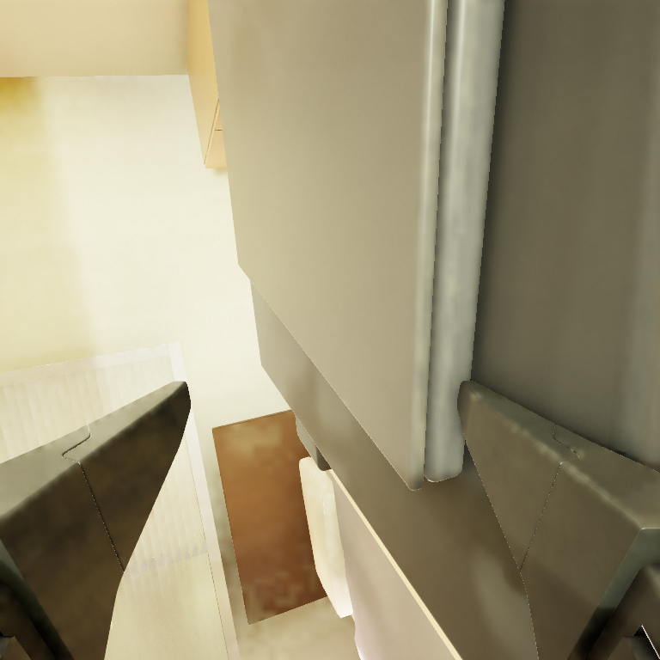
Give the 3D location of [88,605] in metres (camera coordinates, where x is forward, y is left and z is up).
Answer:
(0.097, 0.051, -0.058)

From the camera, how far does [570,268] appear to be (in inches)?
4.18

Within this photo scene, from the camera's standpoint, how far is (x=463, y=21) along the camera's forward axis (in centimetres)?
10.7

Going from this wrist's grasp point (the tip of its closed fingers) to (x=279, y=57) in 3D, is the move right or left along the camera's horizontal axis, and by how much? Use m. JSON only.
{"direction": "left", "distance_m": 0.021}

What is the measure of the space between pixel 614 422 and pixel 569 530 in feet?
0.092

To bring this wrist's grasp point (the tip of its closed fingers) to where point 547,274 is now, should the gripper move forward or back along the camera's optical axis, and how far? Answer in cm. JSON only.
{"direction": "back", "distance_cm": 3.2}

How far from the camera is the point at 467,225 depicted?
12.6cm

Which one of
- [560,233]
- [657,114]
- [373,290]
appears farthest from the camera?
[373,290]

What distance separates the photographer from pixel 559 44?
0.099 m

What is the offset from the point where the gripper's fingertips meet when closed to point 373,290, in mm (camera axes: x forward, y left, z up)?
(12, -17, 32)

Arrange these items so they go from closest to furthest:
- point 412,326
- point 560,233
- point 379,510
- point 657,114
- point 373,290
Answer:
point 657,114, point 560,233, point 412,326, point 373,290, point 379,510

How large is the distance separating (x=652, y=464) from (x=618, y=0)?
0.312 feet

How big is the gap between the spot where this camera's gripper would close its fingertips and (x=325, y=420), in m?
0.191

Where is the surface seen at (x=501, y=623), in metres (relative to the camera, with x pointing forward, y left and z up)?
(0.159, -0.059, -0.101)

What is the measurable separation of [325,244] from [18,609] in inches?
6.03

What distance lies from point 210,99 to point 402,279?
5.440ft

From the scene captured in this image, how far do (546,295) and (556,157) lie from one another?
3.2 cm

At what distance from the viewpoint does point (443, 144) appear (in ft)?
0.390

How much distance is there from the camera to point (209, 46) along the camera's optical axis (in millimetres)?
1365

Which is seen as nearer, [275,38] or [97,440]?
[97,440]

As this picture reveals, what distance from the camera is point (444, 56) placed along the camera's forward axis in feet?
0.355

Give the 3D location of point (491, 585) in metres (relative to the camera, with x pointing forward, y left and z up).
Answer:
(0.160, -0.057, -0.089)

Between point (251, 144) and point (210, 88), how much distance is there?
1.416m

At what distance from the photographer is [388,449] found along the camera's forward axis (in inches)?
6.64

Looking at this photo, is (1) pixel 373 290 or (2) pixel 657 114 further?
(1) pixel 373 290

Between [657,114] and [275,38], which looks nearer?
[657,114]

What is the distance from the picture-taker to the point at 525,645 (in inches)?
5.81
